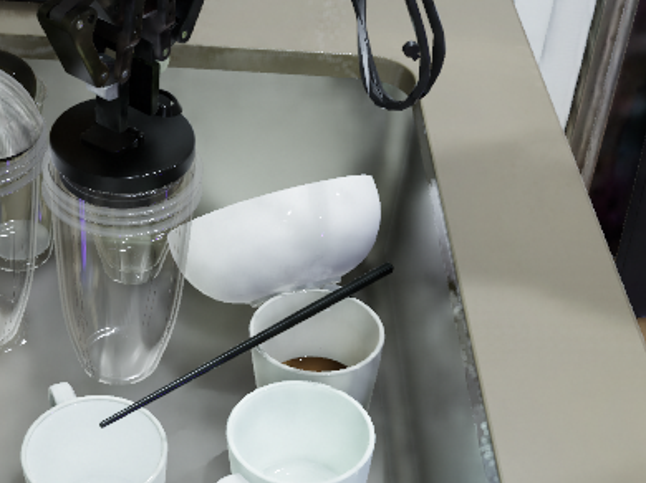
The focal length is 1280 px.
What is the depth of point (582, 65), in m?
2.04
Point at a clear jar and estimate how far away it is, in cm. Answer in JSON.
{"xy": [126, 255], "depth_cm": 82.1}
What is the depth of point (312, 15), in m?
1.00
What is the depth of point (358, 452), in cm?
80.3
